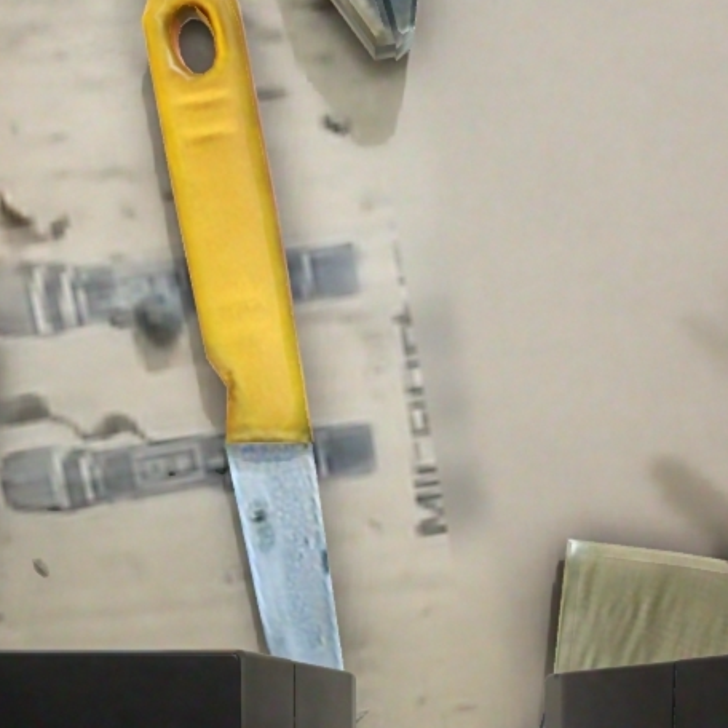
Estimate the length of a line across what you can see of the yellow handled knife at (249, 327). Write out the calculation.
Actual size ≈ 2.2 cm
Edges: (203, 336), (295, 319)
Size in the image = sqrt((295 - 203)^2 + (336 - 319)^2) = 94 px
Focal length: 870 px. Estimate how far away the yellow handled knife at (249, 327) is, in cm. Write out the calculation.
Distance = focal length * actual size / size in the image = 870 * 2.2 / 94 = 20.4 cm
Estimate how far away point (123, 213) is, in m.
0.218
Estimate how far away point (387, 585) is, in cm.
22.7
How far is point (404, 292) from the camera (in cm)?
22.0
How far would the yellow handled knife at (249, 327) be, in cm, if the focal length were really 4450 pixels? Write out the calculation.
Distance = focal length * actual size / size in the image = 4450 * 2.2 / 94 = 104.1 cm
